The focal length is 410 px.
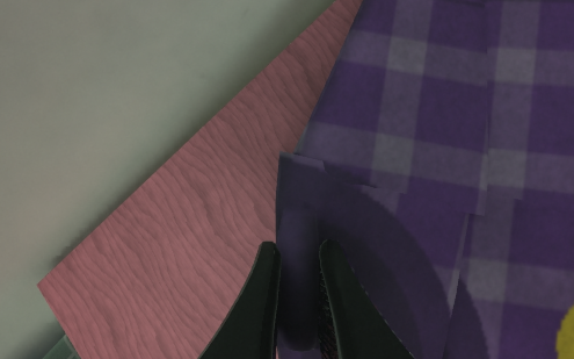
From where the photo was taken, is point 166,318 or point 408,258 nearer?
point 408,258

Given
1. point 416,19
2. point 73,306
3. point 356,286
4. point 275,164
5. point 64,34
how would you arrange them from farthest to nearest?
point 73,306 → point 275,164 → point 416,19 → point 64,34 → point 356,286

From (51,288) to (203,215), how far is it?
97 mm

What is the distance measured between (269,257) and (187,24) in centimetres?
11.0

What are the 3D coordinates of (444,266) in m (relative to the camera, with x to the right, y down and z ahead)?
(0.058, 0.032, 0.151)

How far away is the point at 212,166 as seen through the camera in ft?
0.670

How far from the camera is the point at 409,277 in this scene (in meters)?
0.149

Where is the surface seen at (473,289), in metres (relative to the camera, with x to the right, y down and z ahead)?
(0.069, 0.041, 0.152)

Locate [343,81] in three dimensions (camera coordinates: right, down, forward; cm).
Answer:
(2.2, -3.7, 15.6)

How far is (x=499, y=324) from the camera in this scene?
0.151 m

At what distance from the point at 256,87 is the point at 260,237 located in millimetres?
73

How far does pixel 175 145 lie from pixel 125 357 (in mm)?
115

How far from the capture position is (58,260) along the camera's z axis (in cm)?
23.8

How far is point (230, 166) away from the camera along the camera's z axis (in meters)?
0.202

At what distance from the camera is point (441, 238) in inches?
5.94

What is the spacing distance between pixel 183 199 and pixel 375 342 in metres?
0.142

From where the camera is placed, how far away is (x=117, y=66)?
6.28 inches

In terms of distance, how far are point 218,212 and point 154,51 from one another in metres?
0.079

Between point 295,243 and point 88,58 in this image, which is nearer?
point 295,243

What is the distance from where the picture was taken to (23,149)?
156mm

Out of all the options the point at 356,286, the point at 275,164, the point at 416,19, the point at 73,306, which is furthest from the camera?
the point at 73,306

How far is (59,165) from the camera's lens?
0.582ft

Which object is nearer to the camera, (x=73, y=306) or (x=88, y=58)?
(x=88, y=58)
